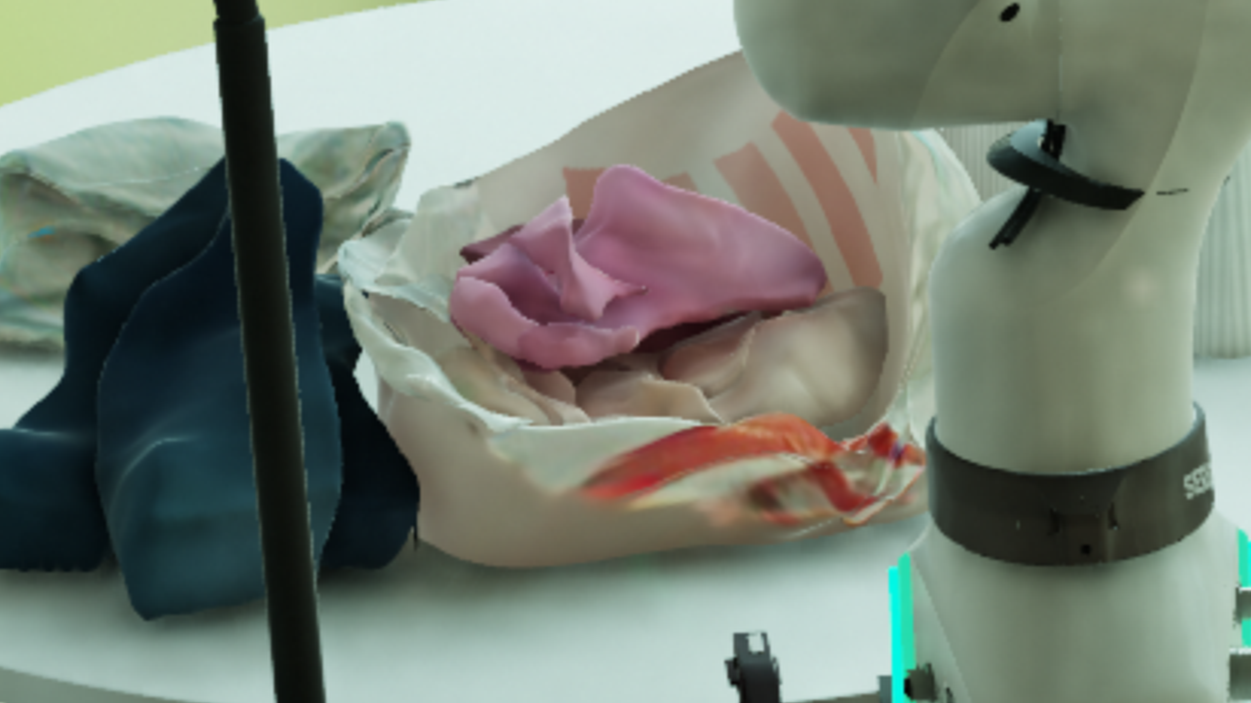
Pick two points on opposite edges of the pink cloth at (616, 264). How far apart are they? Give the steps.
Physical span: about 16.3 cm
Endpoints: (451, 312), (766, 221)
Apparent span = sqrt((766 - 451)^2 + (312 - 221)^2) = 328 px
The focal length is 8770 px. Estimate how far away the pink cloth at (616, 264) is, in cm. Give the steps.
Depth = focal length * physical span / apparent span = 8770 * 16.3 / 328 = 435.8 cm
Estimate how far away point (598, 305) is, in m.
4.149
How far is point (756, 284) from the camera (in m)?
4.194
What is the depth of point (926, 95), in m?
3.575
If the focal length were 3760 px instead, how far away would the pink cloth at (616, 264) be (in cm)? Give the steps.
Depth = focal length * physical span / apparent span = 3760 * 16.3 / 328 = 186.9 cm
